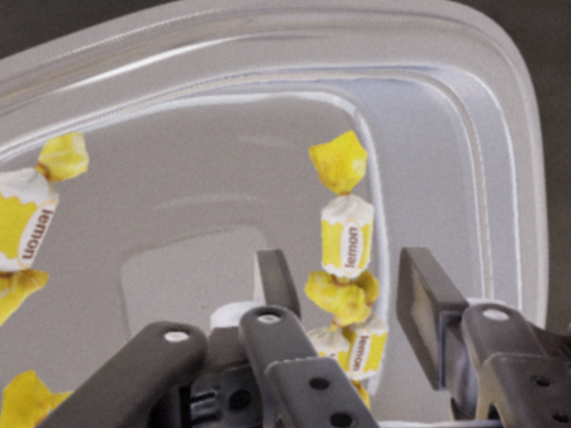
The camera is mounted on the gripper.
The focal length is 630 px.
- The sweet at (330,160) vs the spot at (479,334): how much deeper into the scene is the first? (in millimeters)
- about 67 millimeters
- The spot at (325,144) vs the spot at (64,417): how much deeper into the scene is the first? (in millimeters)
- about 95 millimeters
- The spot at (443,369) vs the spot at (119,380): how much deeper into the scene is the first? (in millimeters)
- about 38 millimeters
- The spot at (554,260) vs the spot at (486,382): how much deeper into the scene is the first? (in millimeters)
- about 144 millimeters
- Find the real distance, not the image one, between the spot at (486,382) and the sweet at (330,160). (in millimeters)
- about 93 millimeters
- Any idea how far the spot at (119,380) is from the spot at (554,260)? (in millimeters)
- about 200 millimeters
